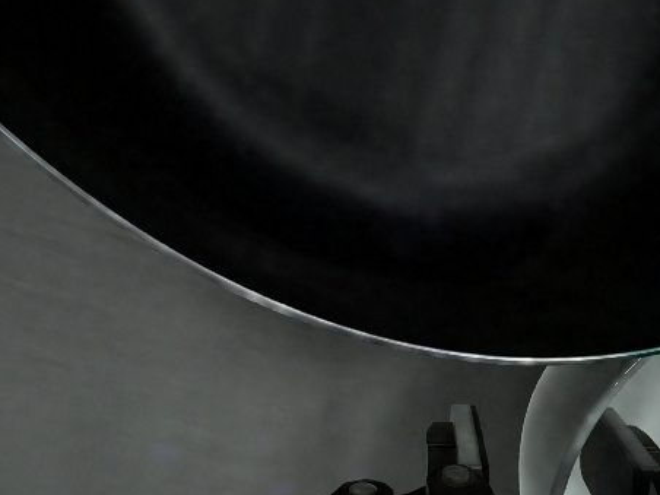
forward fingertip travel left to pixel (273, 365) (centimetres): 4.0
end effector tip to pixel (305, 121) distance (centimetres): 11.6
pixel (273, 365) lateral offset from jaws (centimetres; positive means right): -7.9
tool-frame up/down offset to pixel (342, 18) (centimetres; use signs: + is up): 11.6
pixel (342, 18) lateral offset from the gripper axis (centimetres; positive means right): -5.3
